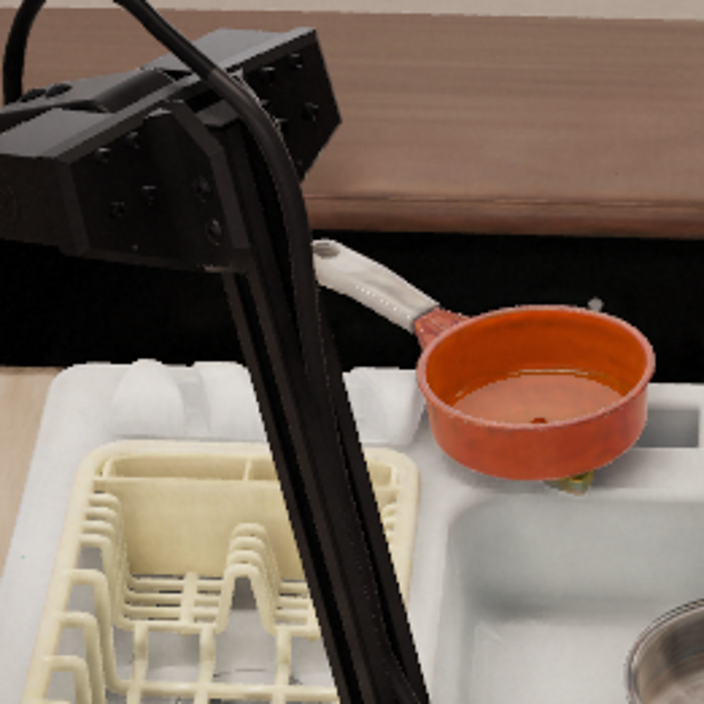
Can you tell how far the orange pan @ [503, 365] is from the camera? A rough figure will do.
Answer:
171 cm
Which is farther from the spot the photo was taken from, the spot at pixel [184, 90] or the yellow dish rack @ [244, 527]?
Answer:
the yellow dish rack @ [244, 527]
Range to the spot at pixel [592, 325]? A rough figure will do.
Answer:
170 cm
How far is the spot at pixel [138, 678] from where the picture was taken? A rough figure will do.
Answer:
164 cm
Determine whether the spot at pixel [200, 697] is located at a distance greater than 70 cm from the camera. Reply YES or NO.
Answer:
YES
The spot at pixel [624, 586]: more than 90 cm from the lens or not? Reply YES or NO.
Answer:
YES
Looking at this photo, what's the depth of the spot at pixel [155, 184]? A rough figure will do.
Answer:
128 cm
